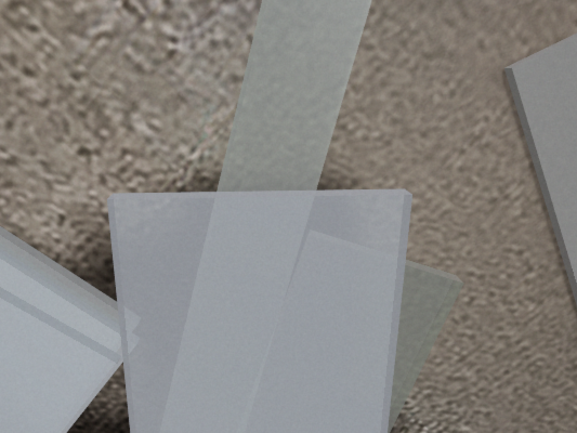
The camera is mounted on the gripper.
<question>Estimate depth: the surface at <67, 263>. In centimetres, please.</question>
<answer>11.5 cm</answer>
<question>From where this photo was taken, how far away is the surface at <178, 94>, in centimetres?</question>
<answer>10.5 cm</answer>
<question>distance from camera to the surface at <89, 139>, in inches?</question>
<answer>4.2 in</answer>
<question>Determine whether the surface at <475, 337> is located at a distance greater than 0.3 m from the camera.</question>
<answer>No</answer>
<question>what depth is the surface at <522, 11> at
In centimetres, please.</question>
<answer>10.5 cm</answer>
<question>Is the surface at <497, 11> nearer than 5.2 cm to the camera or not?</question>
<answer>No</answer>
